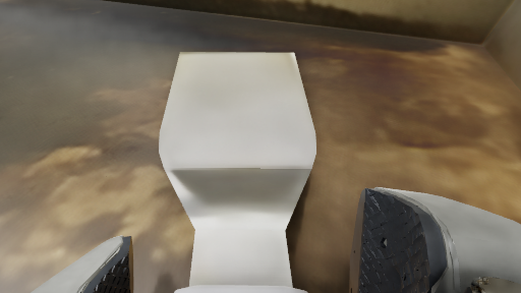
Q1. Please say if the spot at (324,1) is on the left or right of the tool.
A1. right

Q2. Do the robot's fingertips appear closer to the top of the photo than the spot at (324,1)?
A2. no

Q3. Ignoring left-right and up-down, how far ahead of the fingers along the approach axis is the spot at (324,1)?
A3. 219 mm

